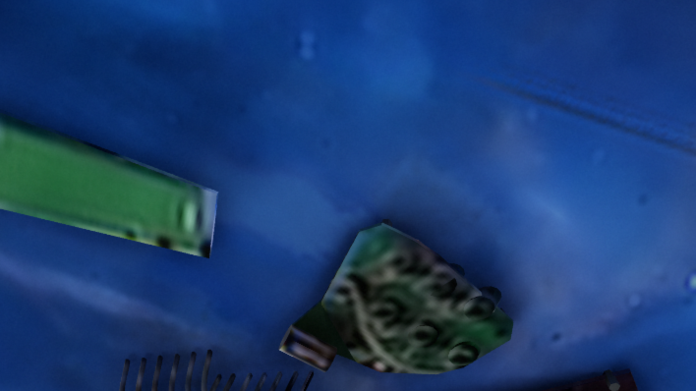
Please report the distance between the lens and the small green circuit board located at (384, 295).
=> About 14.0 centimeters
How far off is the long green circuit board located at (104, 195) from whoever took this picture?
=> About 13.1 centimeters
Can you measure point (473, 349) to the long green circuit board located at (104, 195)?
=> About 9.6 centimeters
